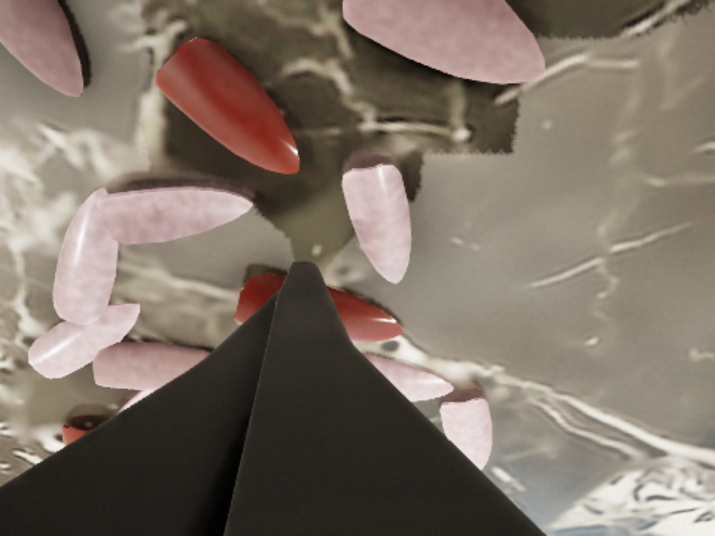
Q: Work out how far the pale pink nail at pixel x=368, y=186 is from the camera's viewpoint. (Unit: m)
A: Approx. 0.097 m.
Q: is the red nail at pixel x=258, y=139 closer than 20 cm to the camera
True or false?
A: True.
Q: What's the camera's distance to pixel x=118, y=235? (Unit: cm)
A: Approx. 10.3 cm.
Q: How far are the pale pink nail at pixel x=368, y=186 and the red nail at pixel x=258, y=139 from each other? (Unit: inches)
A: Approx. 0.6 in.
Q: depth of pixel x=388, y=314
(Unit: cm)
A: Approx. 11.3 cm.
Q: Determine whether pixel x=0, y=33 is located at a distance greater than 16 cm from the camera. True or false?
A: False.
